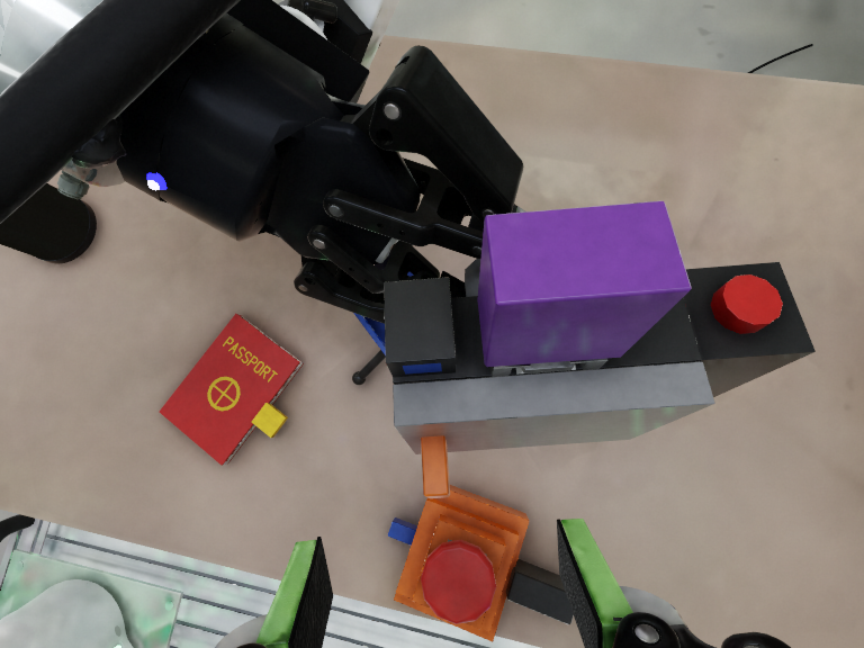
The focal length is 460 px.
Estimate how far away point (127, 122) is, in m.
0.148
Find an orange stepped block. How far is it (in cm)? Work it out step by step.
Location: (459, 534)
Edges: (458, 627), (508, 507)
Size in pixels = sqrt((508 - 458)^2 + (627 - 507)^2) = 130 px
Real size ≈ 10.8 cm
Depth = focal length * real size / size in pixels = 460 * 10.8 / 130 = 38.2 cm
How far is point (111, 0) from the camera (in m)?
0.117
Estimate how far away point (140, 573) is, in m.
0.584
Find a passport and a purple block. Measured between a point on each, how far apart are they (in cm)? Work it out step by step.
Passport: at (208, 405), depth ≈ 46.1 cm
Purple block: at (585, 312), depth ≈ 11.4 cm
Offset across the image ≈ 27.7 cm
Depth offset = 46.1 - 11.4 = 34.7 cm
Total distance = sqrt(offset across the image^2 + depth offset^2) = sqrt(27.7^2 + 34.7^2) = 44.4 cm
